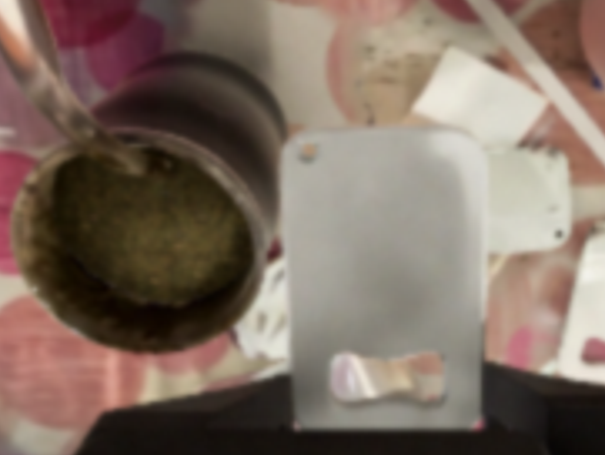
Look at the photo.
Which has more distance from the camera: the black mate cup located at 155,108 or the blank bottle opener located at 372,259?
The black mate cup.
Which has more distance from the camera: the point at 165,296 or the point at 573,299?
The point at 573,299.
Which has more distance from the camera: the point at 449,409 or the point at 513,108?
The point at 513,108.
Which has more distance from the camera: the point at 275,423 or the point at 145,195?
The point at 145,195.
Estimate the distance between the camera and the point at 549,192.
0.363 m.
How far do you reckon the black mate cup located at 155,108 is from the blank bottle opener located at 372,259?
0.114 m.
